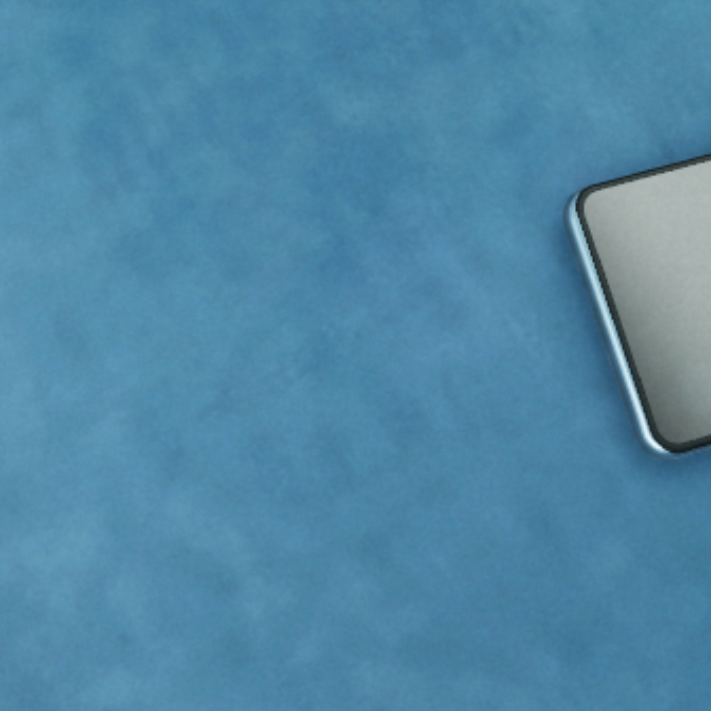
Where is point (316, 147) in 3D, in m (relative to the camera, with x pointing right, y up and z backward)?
(-0.010, 0.053, -0.401)

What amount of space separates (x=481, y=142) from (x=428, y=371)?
0.062m

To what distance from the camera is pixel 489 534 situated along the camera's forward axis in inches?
14.92

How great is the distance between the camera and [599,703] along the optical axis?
370mm

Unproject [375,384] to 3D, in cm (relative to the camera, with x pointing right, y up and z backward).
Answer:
(0.5, -0.7, -38.7)

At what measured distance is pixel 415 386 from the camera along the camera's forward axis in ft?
1.270

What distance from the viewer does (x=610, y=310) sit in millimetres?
384

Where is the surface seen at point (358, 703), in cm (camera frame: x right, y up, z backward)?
(0.1, -8.1, -36.9)

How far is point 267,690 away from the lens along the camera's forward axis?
0.369 meters

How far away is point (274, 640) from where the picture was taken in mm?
372

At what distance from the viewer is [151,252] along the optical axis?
1.290ft

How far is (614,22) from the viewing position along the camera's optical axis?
41.1cm

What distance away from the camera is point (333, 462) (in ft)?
1.254
